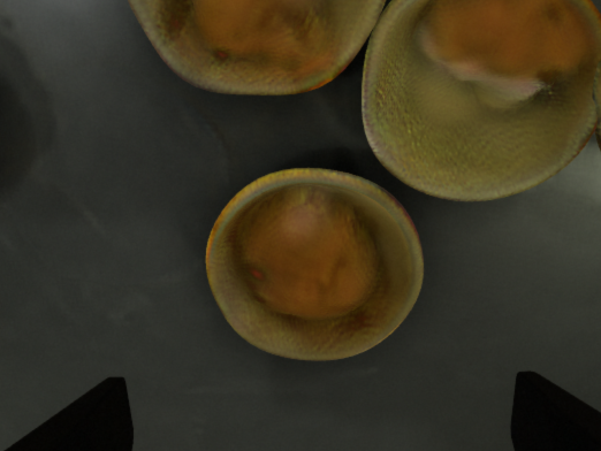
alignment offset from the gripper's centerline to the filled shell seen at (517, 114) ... 47 mm to the right, then 38 mm up
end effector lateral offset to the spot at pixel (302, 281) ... 3 mm to the left
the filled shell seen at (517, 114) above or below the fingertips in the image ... above
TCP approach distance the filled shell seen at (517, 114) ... 54 mm
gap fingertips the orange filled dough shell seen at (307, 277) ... 41 mm
